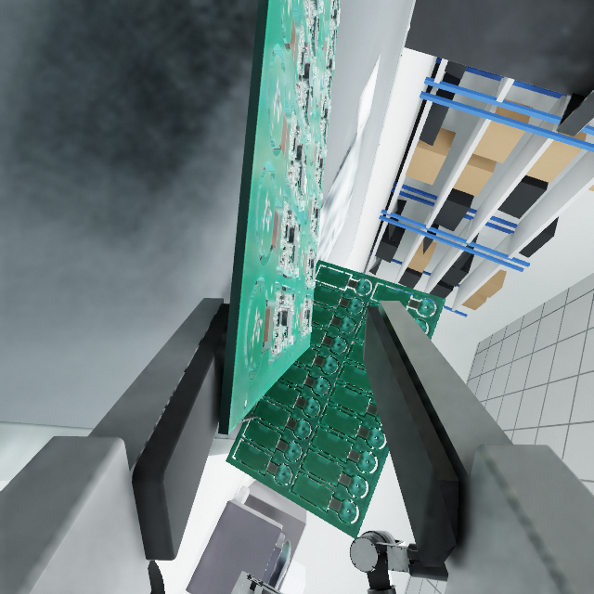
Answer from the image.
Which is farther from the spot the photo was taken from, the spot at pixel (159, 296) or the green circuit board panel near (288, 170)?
The spot at pixel (159, 296)
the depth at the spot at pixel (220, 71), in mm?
Approximately 150 millimetres
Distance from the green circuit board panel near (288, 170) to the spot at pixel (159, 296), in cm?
Approximately 10.7 centimetres
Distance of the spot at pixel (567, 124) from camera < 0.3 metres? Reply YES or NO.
NO
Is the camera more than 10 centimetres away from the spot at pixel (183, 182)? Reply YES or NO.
YES
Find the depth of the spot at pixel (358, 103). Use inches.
Approximately 15.9 inches
